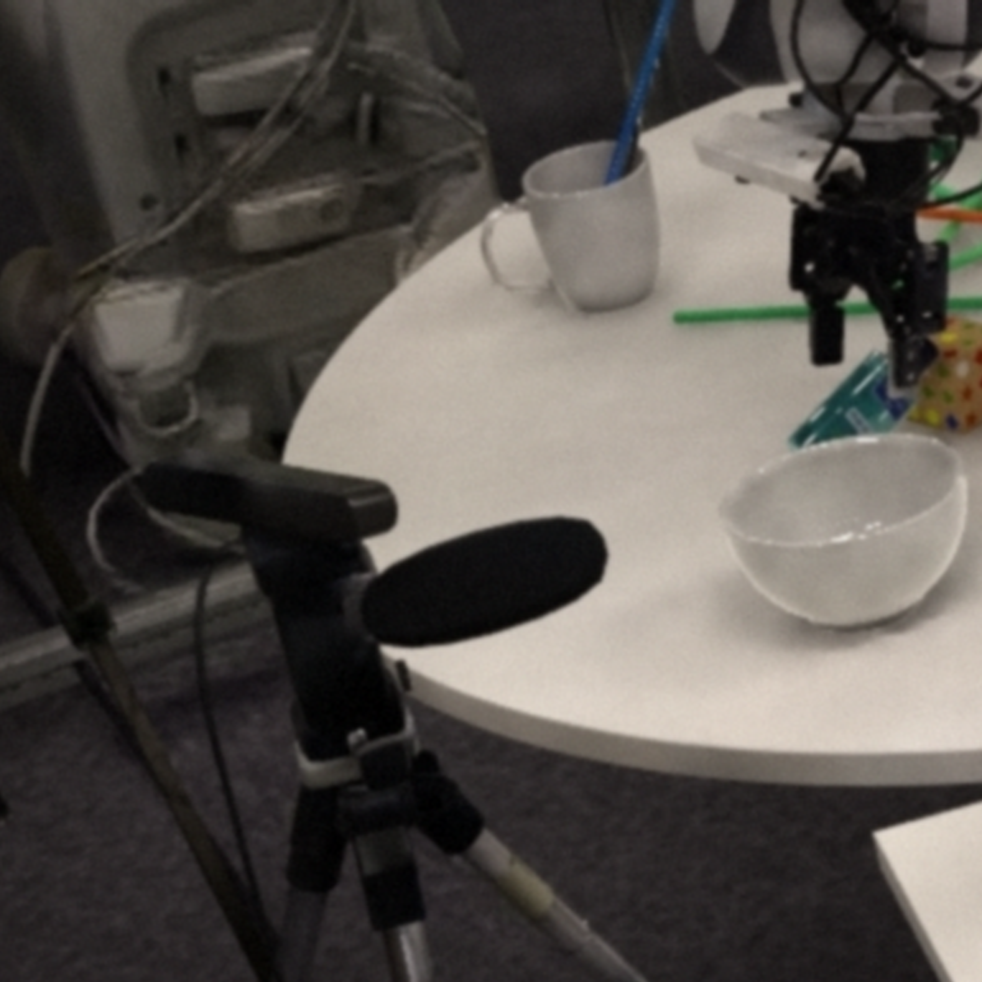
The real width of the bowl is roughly 0.5 ft.
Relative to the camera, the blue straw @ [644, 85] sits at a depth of 14.6 ft.
